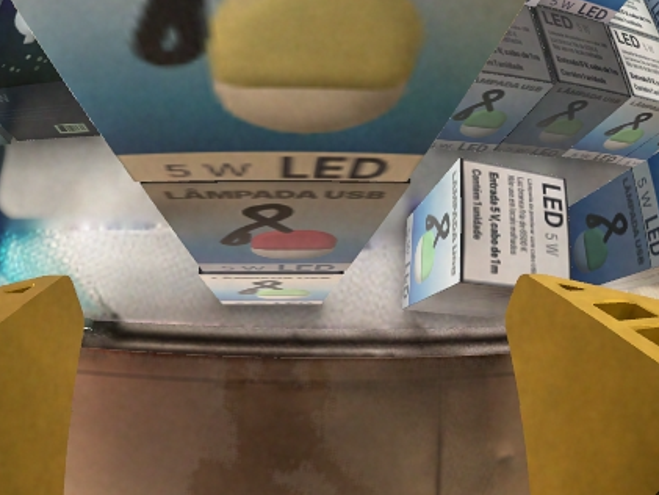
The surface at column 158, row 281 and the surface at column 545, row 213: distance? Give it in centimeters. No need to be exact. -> 22 cm
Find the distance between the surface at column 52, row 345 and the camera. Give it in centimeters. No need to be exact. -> 8 cm
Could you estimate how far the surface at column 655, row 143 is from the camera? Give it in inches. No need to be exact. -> 12 in
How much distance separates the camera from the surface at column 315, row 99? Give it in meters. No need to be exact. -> 0.07 m
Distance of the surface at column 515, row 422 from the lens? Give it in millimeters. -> 375 mm
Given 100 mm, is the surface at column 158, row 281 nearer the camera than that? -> Nope
